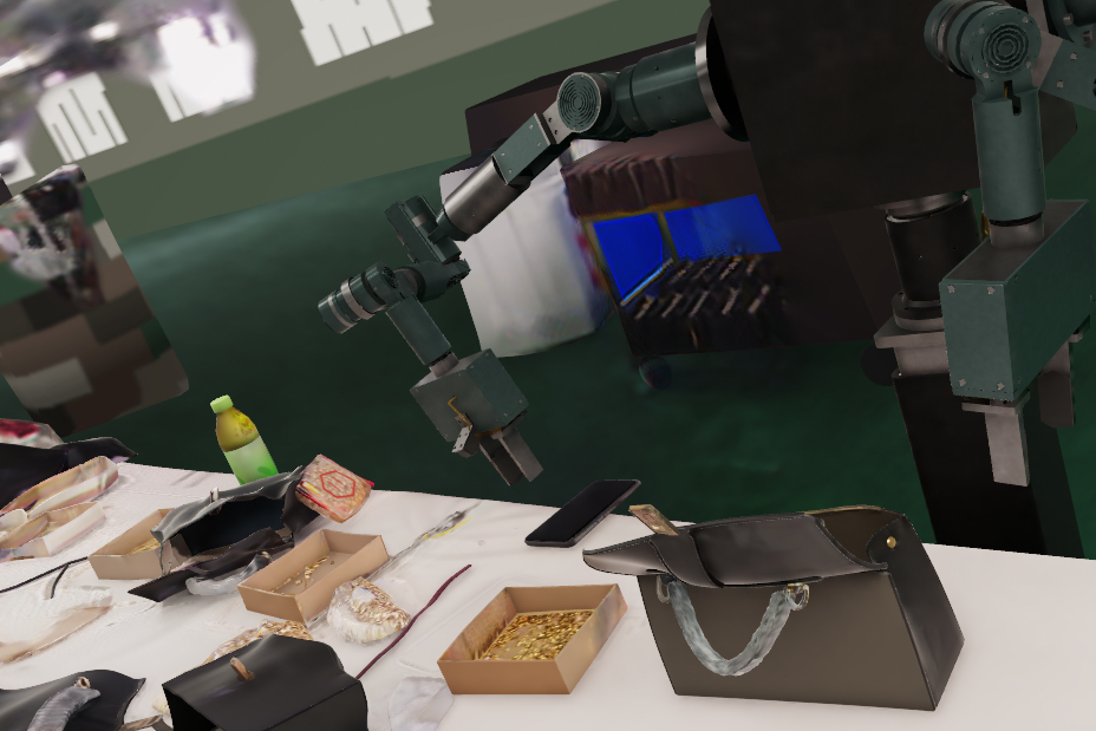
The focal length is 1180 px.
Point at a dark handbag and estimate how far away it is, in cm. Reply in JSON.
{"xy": [705, 598], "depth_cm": 100.4}
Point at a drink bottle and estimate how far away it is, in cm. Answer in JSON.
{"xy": [241, 450], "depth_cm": 185.1}
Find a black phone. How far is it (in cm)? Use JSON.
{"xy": [580, 514], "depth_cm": 149.4}
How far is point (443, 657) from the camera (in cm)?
121.4
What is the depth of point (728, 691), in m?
1.045
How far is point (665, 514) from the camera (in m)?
3.234
